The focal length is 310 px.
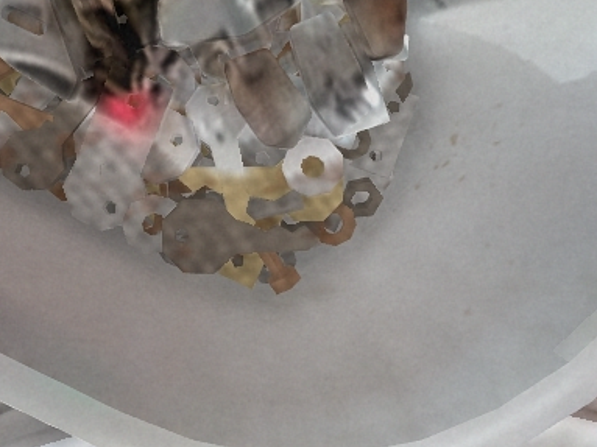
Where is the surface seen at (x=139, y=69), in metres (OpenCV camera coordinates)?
(-0.042, -0.040, 0.071)

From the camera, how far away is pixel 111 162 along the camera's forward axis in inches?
2.73

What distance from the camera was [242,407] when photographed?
51 mm

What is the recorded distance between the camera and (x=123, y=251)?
0.244 ft

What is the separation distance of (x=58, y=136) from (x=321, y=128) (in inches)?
2.67

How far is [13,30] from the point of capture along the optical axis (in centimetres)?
6.0

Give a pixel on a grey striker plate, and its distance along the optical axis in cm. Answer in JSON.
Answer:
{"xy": [50, 64], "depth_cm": 6.2}

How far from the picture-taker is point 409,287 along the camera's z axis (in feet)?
0.253

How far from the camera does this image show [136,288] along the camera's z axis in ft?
0.212

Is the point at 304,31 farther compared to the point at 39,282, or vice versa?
the point at 304,31

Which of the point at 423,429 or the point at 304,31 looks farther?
the point at 304,31

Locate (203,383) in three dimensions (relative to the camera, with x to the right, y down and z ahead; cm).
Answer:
(-1.8, 2.9, 5.3)

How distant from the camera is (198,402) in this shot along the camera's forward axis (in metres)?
0.049

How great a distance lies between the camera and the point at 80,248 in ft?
0.210

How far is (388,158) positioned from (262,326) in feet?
0.201

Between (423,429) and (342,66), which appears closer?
(423,429)

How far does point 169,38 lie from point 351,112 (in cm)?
4.8
